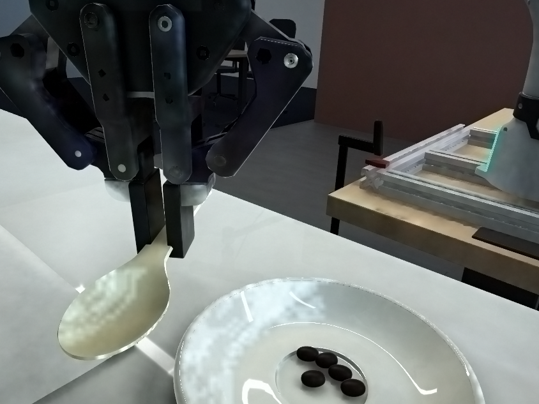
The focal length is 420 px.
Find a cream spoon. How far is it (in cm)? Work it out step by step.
Pixel: (124, 313)
Edge pixels: (64, 352), (166, 272)
Size in the image = √((166 − 64)² + (352 − 272)²) = 130 px
Actual size ≈ 4.9 cm
Depth = focal length × actual size / size in the image = 420 × 4.9 / 130 = 15.8 cm
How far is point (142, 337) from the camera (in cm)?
13.9
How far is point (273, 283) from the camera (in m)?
0.223
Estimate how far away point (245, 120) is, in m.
0.162
